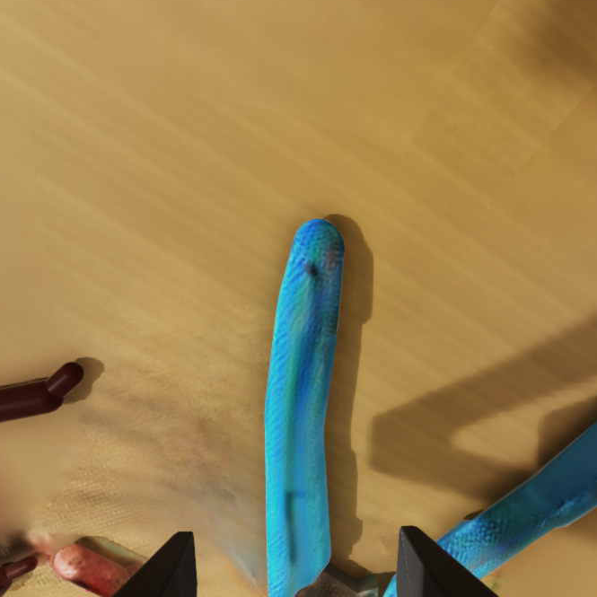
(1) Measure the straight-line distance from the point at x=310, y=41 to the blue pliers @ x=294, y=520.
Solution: Roughly 0.099 m
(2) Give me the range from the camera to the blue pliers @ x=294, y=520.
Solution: Roughly 0.136 m
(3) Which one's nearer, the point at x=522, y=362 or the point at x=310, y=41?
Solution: The point at x=310, y=41
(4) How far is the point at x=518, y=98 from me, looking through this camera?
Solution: Roughly 0.117 m
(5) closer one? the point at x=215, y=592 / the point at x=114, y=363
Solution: The point at x=114, y=363
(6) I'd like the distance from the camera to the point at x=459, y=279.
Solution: Roughly 0.128 m
